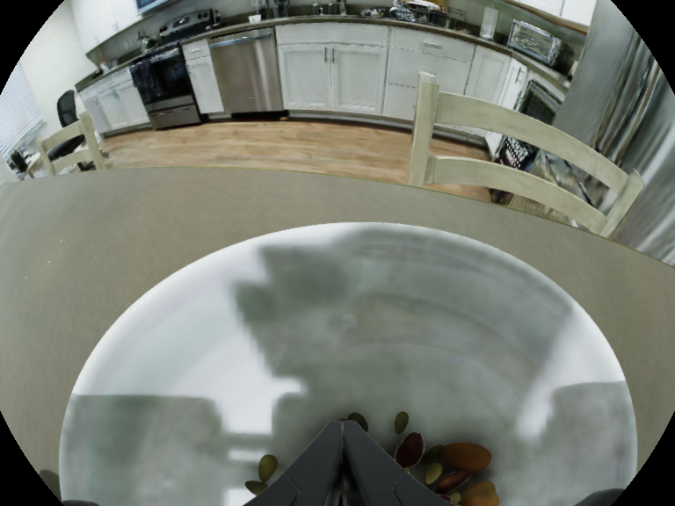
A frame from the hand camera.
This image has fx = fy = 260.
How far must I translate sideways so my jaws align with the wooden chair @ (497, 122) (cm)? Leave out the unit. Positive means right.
+23.7
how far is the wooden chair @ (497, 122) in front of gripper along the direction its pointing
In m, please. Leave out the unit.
0.212
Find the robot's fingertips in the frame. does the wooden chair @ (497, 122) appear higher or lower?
higher
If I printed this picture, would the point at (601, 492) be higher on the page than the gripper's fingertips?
no
